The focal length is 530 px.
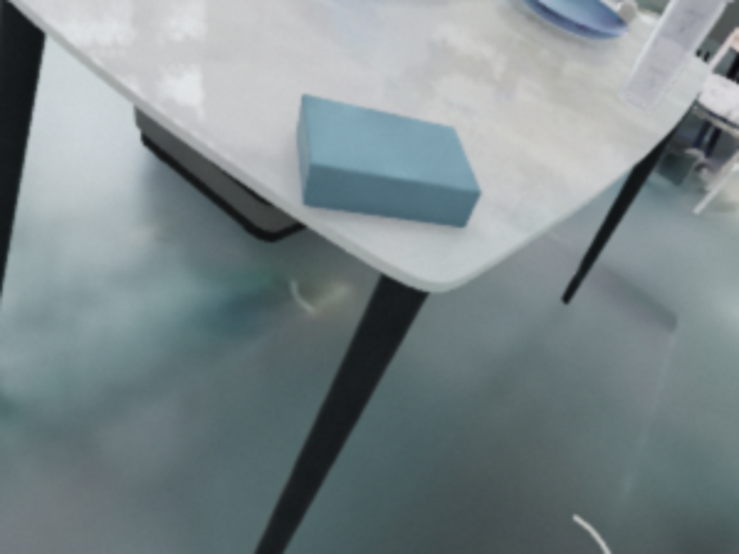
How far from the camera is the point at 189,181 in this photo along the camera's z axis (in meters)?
1.541

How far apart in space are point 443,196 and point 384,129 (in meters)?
0.077

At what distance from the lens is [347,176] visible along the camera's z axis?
402mm

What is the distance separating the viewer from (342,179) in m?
0.403

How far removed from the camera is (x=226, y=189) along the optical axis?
1.426 metres

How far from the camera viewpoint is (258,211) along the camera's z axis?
1379 mm

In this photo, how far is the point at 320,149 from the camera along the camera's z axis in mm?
406

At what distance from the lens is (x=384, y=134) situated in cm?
44.6

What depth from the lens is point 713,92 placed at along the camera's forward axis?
7.065 ft

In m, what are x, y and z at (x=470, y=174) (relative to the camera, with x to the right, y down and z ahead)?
(0.092, -0.079, 0.439)

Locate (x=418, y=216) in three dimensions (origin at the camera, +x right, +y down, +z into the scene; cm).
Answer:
(4.9, -4.4, 43.5)
